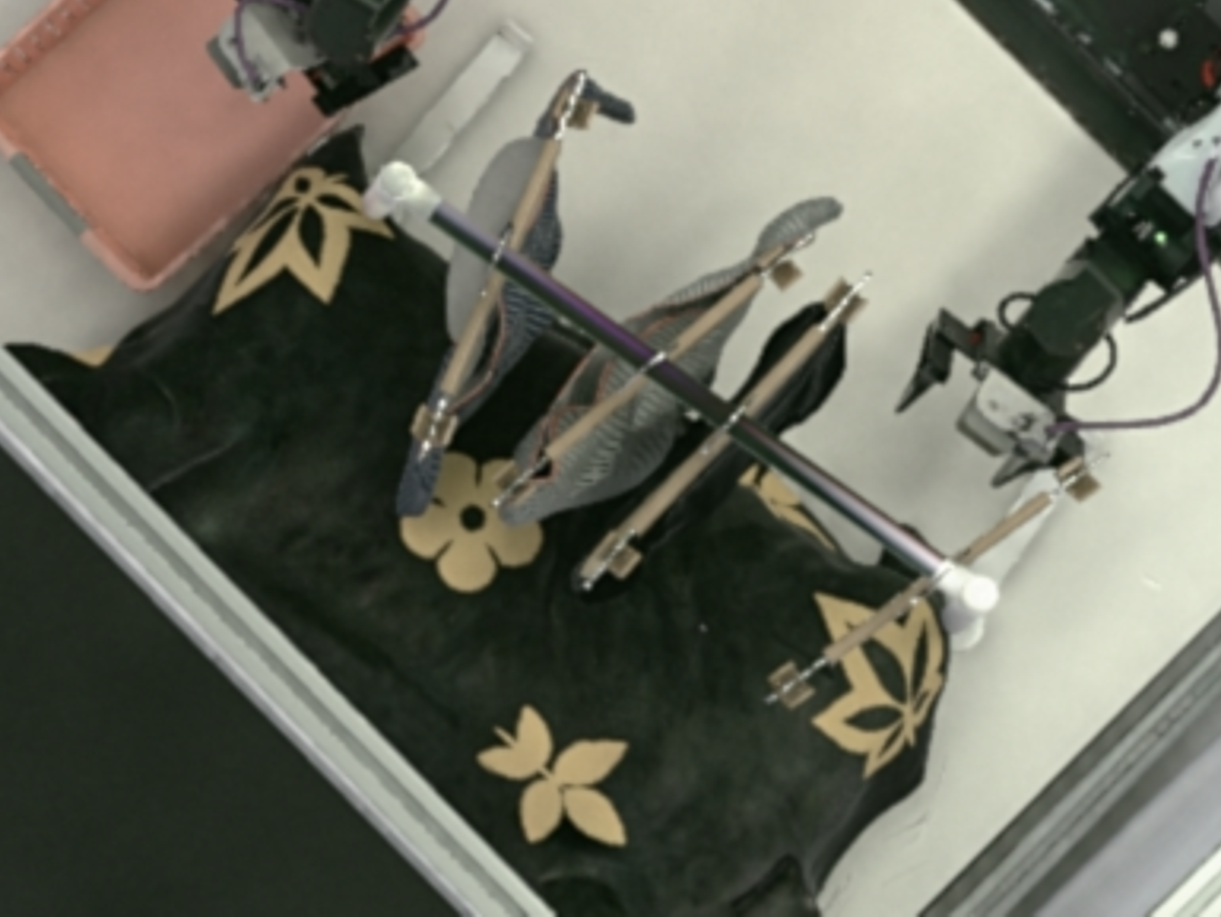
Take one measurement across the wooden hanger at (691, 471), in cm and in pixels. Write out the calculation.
True span ≈ 29.0 cm
Edges: (585, 590), (870, 273)
Span in the image = sqrt((870 - 585)^2 + (590 - 273)^2) = 426 px
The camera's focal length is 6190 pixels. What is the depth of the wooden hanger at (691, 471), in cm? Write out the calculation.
Distance from the camera = focal length * true span / span in the image = 6190 * 29.0 / 426 = 421.4 cm
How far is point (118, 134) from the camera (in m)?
4.69
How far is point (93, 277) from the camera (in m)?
4.68
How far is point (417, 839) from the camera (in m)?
3.68
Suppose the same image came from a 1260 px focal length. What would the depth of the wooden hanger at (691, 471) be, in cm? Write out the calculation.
Distance from the camera = focal length * true span / span in the image = 1260 * 29.0 / 426 = 85.8 cm
